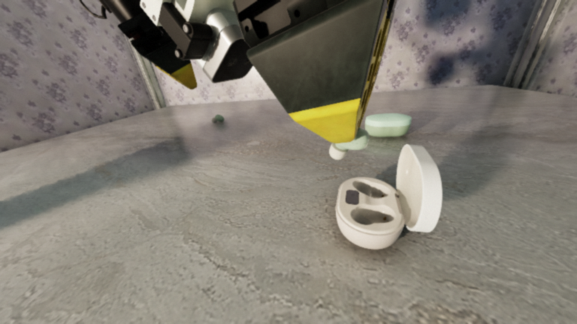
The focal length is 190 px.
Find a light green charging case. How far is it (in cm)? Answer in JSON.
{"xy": [395, 125], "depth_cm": 25.2}
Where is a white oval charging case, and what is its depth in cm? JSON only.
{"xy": [363, 216], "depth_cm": 12.2}
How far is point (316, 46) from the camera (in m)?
0.07
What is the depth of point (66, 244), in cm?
13.8
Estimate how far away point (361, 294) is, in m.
0.09
